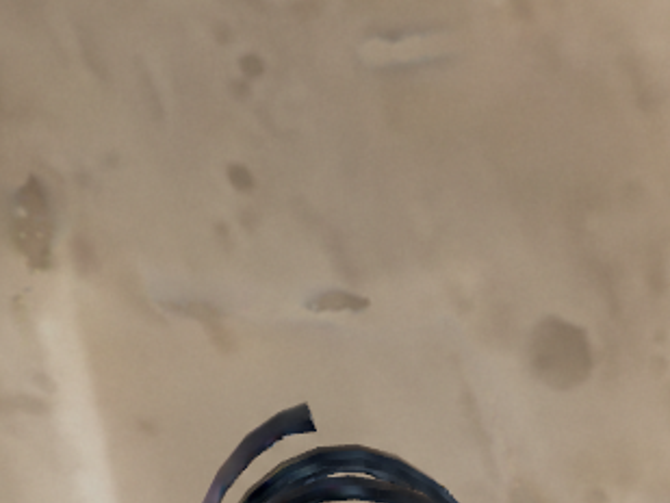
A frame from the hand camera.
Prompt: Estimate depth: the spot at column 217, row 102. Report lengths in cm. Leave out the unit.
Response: 15.9

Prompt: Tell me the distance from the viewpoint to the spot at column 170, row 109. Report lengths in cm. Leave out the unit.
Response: 16.0

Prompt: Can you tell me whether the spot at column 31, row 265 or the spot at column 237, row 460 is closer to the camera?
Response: spot at column 237, row 460

